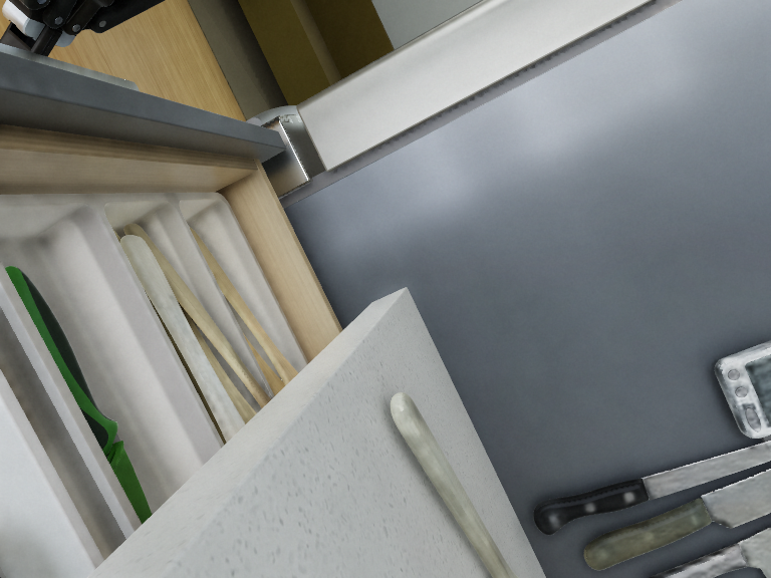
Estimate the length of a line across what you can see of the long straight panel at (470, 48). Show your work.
Physical span ≈ 7.4 cm
Edges: (454, 16), (491, 87)
Span in the image = √((491 - 454)² + (87 - 16)²) = 80 px
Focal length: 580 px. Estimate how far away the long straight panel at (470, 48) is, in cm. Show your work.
Depth = focal length × physical span / span in the image = 580 × 7.4 / 80 = 53.6 cm
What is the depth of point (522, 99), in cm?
51.5
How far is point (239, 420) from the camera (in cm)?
39.8
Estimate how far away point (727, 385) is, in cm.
50.0
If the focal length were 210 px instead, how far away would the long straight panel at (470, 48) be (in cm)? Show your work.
Depth = focal length × physical span / span in the image = 210 × 7.4 / 80 = 19.4 cm
